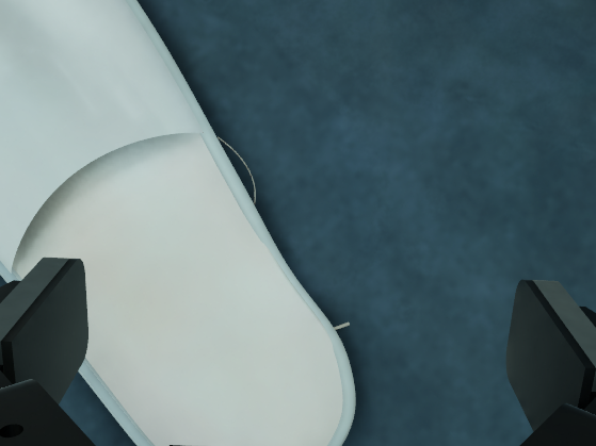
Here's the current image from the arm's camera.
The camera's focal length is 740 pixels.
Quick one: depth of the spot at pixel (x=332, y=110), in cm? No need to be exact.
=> 27 cm
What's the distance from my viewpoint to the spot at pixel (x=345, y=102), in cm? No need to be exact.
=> 27 cm
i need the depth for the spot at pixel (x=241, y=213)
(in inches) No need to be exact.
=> 10 in
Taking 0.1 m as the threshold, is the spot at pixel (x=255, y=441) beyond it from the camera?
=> Yep
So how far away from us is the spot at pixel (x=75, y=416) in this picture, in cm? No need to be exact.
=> 26 cm
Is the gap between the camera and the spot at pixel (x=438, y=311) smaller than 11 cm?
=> Nope
